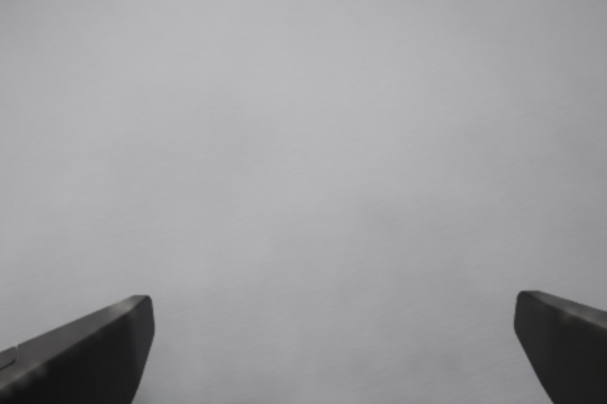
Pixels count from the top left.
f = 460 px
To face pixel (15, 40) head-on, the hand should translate 17.4 cm to the left and 7.8 cm up.
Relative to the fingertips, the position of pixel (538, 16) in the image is higher.
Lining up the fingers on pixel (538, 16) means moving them 12.7 cm to the right and 9.0 cm up.
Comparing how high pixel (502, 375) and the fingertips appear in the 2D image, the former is lower.
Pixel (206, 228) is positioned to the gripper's left.
